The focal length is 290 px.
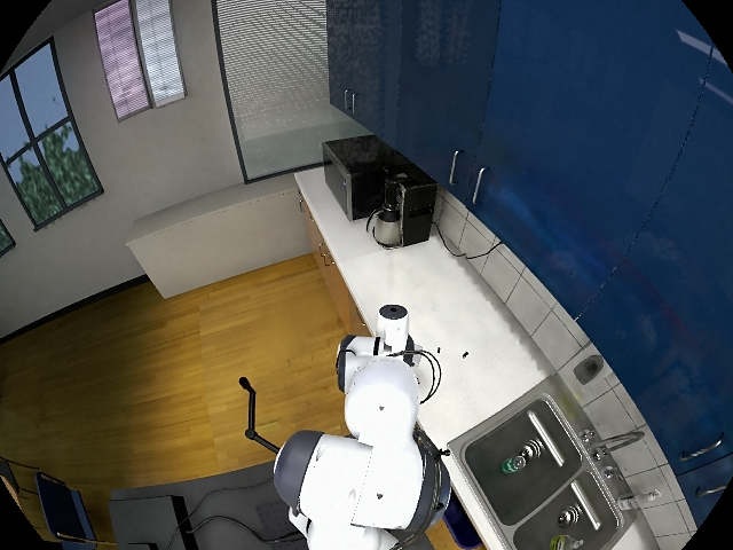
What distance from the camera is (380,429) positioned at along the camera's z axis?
0.306 metres

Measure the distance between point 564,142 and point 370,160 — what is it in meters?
1.199

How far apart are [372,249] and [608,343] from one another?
119.3cm

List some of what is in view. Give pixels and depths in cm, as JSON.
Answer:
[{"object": "cupboard door", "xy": [381, 28], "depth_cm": 78.3}, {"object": "steel coffee carafe", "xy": [384, 229], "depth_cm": 144.3}, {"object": "black coffee maker", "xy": [416, 228], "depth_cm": 143.4}]

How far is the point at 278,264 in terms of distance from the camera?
2627 millimetres

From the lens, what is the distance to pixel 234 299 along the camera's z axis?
2.336m

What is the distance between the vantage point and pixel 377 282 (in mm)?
1339

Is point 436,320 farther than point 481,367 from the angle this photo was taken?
Yes

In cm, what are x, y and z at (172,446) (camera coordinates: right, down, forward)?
(-135.5, 119.5, 143.8)

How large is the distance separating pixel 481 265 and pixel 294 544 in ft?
4.654

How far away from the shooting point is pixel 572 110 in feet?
1.193

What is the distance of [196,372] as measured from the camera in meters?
1.848

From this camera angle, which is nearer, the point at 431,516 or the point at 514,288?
the point at 431,516

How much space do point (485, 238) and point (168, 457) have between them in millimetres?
2395

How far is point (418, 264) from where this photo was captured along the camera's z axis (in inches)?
55.92

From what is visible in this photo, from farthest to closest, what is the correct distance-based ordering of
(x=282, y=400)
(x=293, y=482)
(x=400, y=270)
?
(x=282, y=400) > (x=400, y=270) > (x=293, y=482)

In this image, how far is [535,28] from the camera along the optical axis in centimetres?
33.5

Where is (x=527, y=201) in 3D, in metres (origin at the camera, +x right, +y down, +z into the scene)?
(0.355, -0.163, 0.553)
